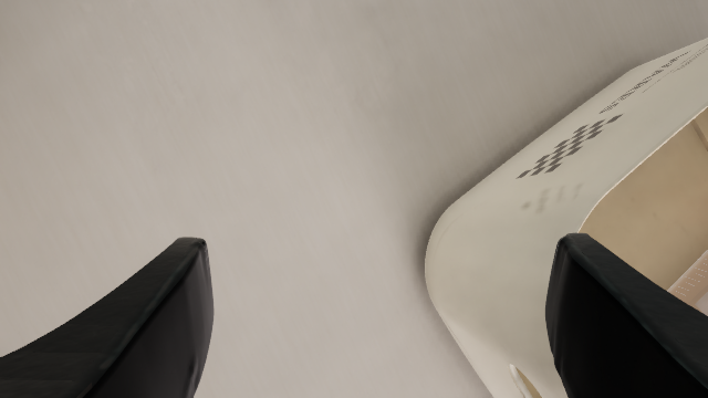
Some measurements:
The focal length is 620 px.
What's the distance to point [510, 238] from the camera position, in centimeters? 23.9 centimeters.
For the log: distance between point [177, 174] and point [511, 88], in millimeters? It comes to 193 millimeters.
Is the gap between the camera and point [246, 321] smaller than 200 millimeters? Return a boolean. false
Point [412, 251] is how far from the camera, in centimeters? I'd estimate 34.1 centimeters.
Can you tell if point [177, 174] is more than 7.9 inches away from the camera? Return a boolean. true
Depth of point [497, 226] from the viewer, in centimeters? Roughly 25.7 centimeters from the viewpoint.
